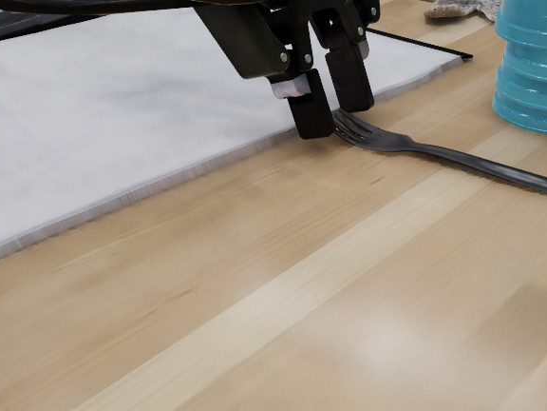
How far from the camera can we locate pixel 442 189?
0.350m

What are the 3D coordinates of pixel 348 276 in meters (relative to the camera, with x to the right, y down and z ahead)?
(0.032, 0.030, 0.295)

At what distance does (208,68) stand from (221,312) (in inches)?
10.49

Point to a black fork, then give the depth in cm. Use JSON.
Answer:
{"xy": [397, 141], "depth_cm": 39.3}

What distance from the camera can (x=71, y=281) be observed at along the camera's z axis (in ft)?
0.998

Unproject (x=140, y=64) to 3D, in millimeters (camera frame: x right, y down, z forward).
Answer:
(-98, -104, 521)

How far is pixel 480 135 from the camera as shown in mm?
398

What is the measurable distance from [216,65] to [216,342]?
28.7 cm

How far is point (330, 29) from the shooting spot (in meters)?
0.413

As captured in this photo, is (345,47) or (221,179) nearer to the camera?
(221,179)

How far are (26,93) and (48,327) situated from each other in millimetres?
253

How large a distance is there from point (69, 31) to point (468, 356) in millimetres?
468

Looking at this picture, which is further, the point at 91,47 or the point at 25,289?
the point at 91,47

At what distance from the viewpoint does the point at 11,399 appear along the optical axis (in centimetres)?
24.8

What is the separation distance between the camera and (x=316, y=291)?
0.945 feet

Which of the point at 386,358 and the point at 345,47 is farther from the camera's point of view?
the point at 345,47

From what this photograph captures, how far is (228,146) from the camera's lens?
39.1cm

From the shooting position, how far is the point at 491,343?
0.256 meters
